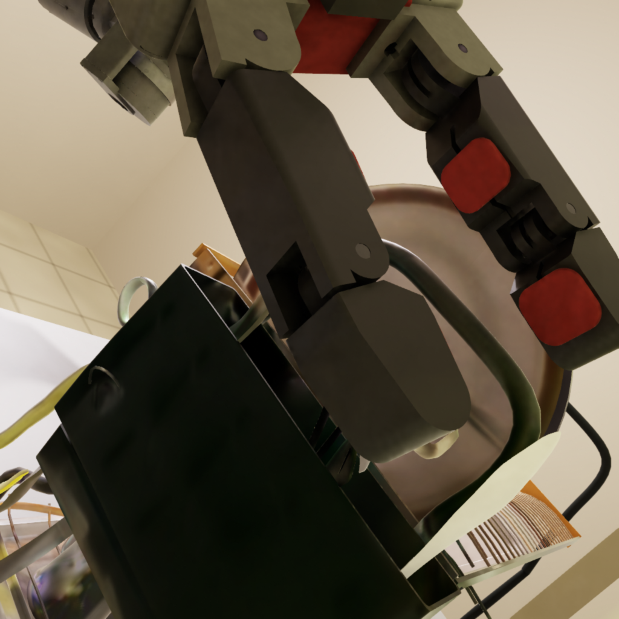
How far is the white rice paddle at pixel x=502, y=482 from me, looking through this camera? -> 248 mm.
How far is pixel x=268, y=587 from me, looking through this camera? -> 293 mm.
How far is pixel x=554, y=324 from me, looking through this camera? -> 291 mm.
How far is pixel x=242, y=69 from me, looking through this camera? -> 227 mm.
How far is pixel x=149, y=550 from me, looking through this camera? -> 326 mm.
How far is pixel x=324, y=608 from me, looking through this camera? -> 279 mm.
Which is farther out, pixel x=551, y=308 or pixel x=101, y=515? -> Pixel x=101, y=515.
